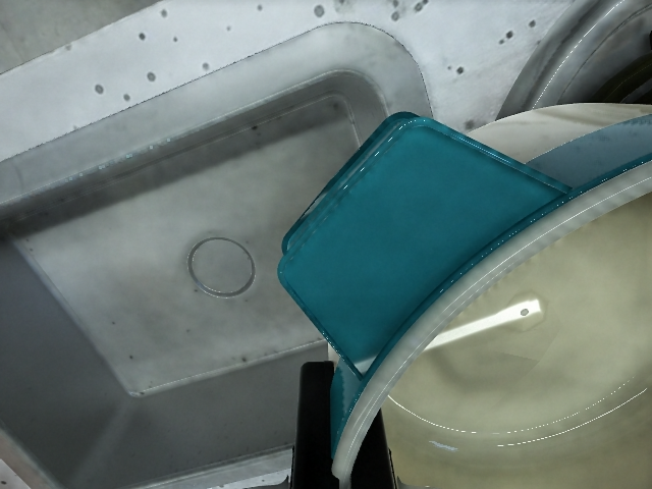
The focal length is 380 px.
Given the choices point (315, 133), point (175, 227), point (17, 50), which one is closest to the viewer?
point (315, 133)

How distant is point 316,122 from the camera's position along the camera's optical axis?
7.77 inches

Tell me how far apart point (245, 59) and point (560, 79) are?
0.323 ft

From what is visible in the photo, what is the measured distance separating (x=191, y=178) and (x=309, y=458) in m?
0.181

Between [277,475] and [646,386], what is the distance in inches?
6.85

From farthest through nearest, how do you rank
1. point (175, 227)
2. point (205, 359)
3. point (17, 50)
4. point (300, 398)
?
1. point (17, 50)
2. point (205, 359)
3. point (175, 227)
4. point (300, 398)

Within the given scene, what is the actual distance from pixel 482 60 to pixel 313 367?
111 mm

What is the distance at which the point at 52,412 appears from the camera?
0.219 m

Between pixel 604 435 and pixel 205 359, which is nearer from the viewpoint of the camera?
pixel 604 435

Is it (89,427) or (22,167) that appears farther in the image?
(89,427)

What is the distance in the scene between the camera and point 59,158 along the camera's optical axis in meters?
0.137

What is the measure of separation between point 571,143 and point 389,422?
4.05 inches

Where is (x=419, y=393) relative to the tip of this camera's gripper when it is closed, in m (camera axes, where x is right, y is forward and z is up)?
(0.028, 0.040, -0.016)

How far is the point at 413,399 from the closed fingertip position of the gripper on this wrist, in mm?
52

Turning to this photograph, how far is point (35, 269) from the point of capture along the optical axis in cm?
23.2

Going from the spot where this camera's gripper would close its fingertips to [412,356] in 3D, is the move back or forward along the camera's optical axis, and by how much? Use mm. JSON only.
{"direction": "back", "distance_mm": 38}

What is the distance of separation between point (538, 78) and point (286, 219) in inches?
5.46

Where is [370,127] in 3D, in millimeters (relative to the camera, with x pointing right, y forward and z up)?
(19, 165, 50)

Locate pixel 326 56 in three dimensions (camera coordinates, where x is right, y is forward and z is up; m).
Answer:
(0.000, 0.123, 0.060)

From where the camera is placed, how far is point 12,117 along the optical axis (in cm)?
13.4

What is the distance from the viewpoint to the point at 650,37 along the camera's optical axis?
0.115 meters

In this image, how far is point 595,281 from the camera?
0.369 ft

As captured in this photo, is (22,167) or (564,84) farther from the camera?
(22,167)

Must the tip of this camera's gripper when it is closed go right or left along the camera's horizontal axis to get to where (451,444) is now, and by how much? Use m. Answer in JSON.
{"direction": "right", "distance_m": 0.041}

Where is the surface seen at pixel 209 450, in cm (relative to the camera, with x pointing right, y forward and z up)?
(-6.5, 21.3, -11.4)

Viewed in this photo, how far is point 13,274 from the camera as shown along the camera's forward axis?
22.0cm

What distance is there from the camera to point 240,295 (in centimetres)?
24.1
